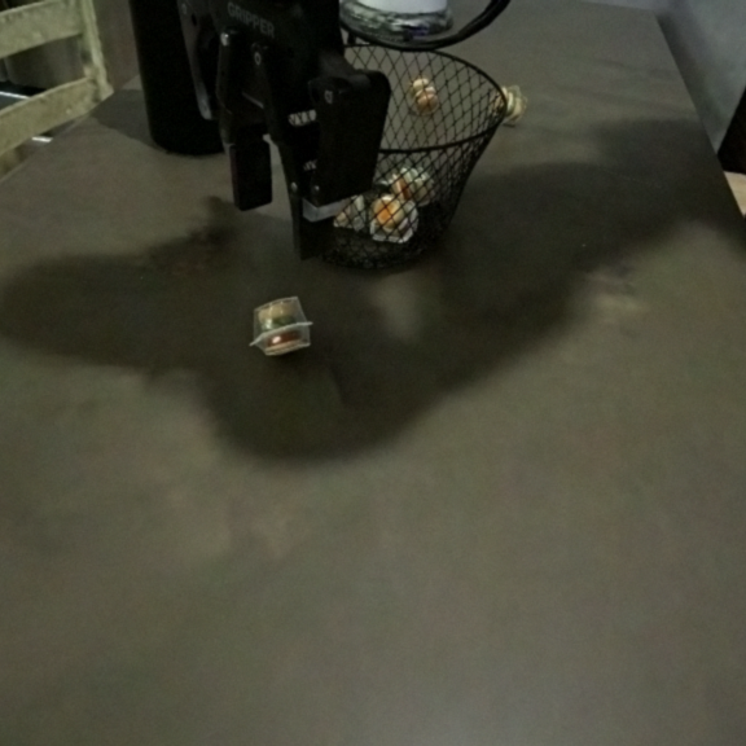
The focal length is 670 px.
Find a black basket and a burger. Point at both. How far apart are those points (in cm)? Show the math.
Black basket: at (425, 246), depth ≈ 51.9 cm
Burger: at (290, 332), depth ≈ 40.9 cm
Difference across the image ≈ 11.4 cm
Depth difference = 51.9 − 40.9 = 11.0 cm
Distance = √(difference across the image² + depth difference²) = √(11.4² + 11.0²) = 15.8 cm
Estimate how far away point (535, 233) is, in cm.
57.0
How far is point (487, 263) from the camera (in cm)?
53.0
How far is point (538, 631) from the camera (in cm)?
30.8
